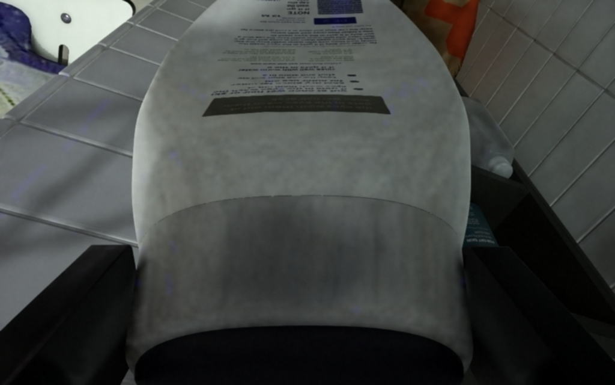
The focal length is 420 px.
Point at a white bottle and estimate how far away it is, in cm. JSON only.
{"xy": [302, 126], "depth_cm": 9.3}
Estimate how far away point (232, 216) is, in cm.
7.4
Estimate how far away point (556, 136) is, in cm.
62.4
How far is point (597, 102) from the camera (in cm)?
57.4
